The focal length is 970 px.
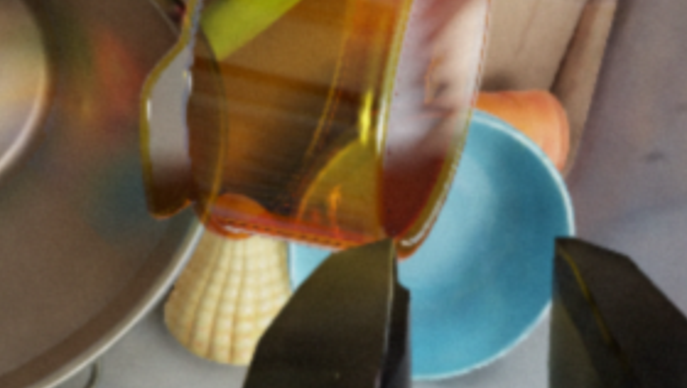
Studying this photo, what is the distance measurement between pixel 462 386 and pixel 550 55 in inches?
4.31

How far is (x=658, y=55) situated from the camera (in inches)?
11.40

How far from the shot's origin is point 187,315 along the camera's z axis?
0.242m

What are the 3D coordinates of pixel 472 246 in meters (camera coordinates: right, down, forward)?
(0.036, 0.015, 0.271)

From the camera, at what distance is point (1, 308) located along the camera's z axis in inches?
7.70

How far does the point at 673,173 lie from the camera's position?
287 mm

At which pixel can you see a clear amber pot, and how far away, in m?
(327, 94), 0.156 m

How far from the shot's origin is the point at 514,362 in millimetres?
281

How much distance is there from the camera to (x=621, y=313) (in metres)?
0.117

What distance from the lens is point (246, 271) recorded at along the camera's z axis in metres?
0.237

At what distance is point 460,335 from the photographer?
267 millimetres

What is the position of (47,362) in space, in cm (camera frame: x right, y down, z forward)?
(-5.4, 3.1, 19.0)
